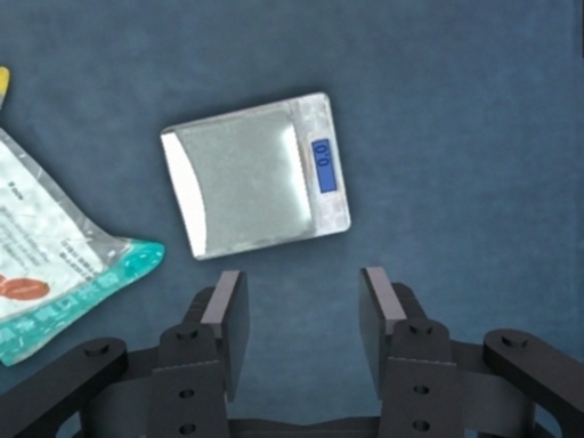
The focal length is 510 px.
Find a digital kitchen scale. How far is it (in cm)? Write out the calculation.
Pixel: (222, 156)
Opposite edges: (175, 194), (339, 159)
Span in pixels = sqrt((339 - 175)**2 + (194 - 159)**2) = 168 px
Physical span ~ 12.5 cm
Distance from the camera = focal length * physical span / span in pixels = 510 * 12.5 / 168 = 37.9 cm
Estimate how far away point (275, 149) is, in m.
0.366
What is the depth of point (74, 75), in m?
0.372
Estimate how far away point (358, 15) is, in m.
0.354
